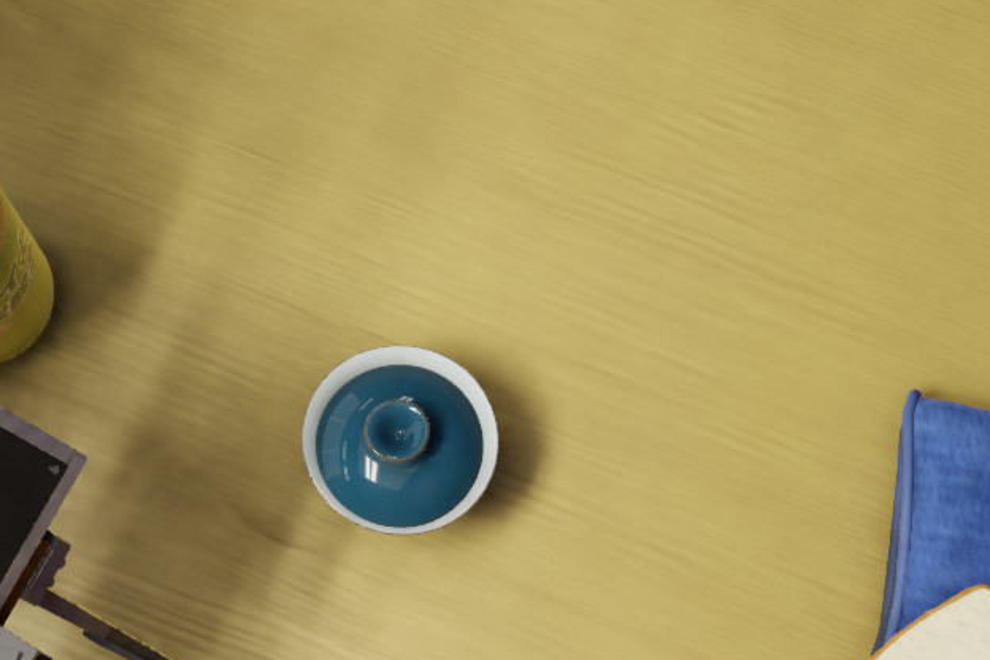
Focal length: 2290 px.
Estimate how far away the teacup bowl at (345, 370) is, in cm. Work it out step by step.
Real span ~ 8.4 cm
Opposite edges: (301, 441), (499, 441)
Span in the image = 499 - 301 = 198 px
Depth = focal length * real span / span in the image = 2290 * 8.4 / 198 = 97.2 cm
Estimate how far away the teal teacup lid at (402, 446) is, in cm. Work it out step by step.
Real span ~ 7.1 cm
Opposite edges: (316, 446), (483, 446)
Span in the image = 483 - 316 = 167 px
Depth = focal length * real span / span in the image = 2290 * 7.1 / 167 = 97.4 cm
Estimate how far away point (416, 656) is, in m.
1.01
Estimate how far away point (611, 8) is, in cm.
105.4
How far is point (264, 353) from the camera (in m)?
1.03
